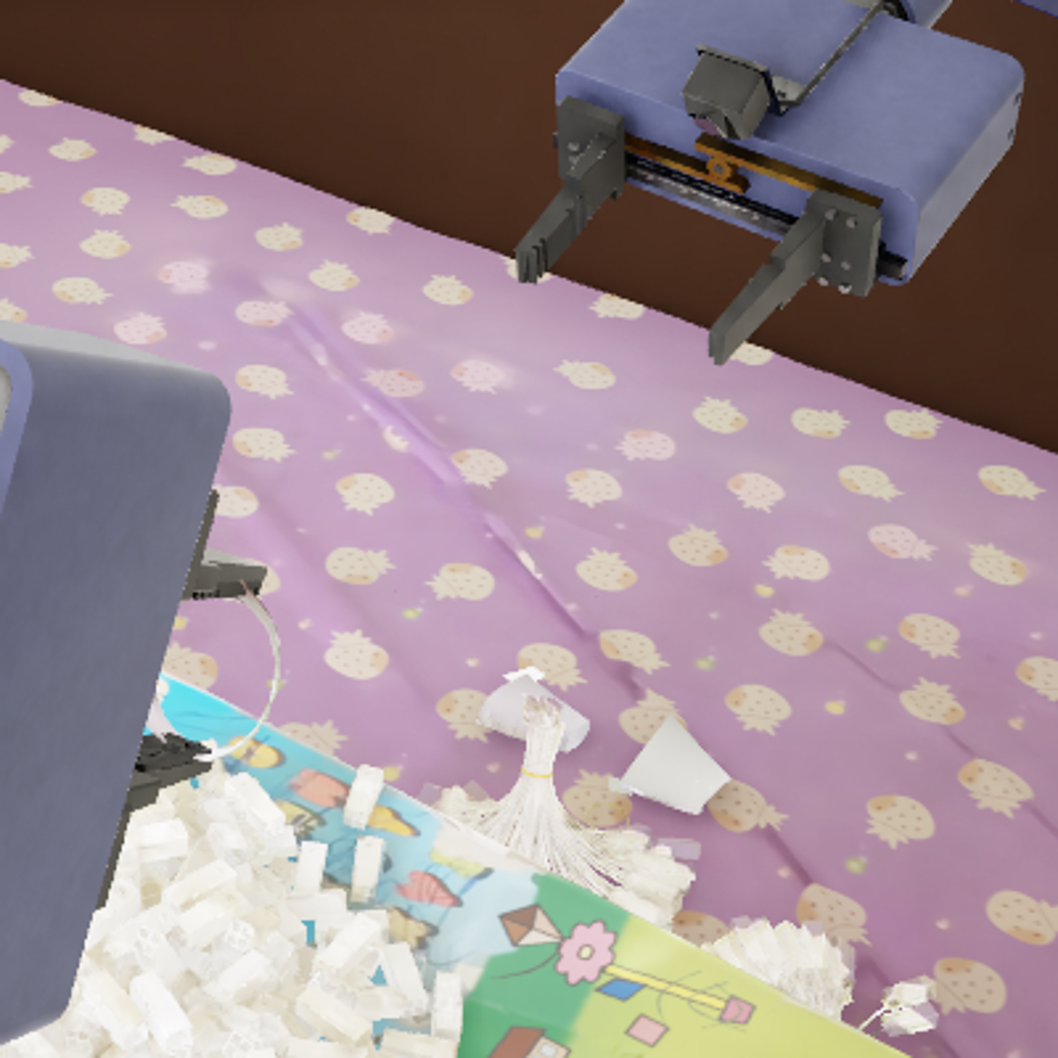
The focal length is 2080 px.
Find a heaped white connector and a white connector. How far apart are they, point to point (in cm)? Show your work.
Heaped white connector: at (350, 948), depth ~ 73.2 cm
White connector: at (223, 837), depth ~ 75.8 cm
Offset in the image plane ~ 5.8 cm
Depth offset = 75.8 - 73.2 = 2.6 cm
Distance = sqrt(offset in the image plane**2 + depth offset**2) = sqrt(5.8**2 + 2.6**2) = 6.4 cm
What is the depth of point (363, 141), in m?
1.824
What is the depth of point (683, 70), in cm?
77.5
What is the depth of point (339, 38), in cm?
178.6
